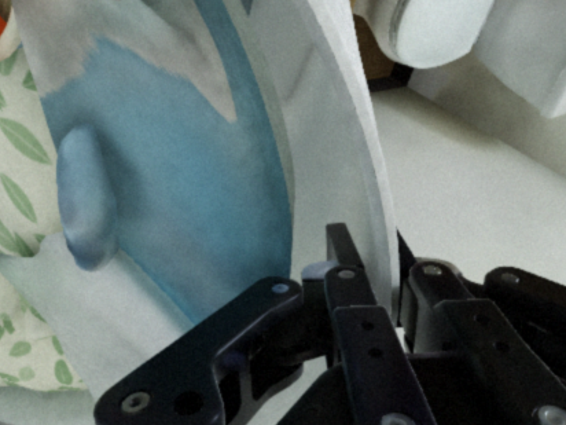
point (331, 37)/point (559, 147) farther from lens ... point (559, 147)
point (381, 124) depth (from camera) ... 184.8 cm
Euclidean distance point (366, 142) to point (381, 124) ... 182.2 cm
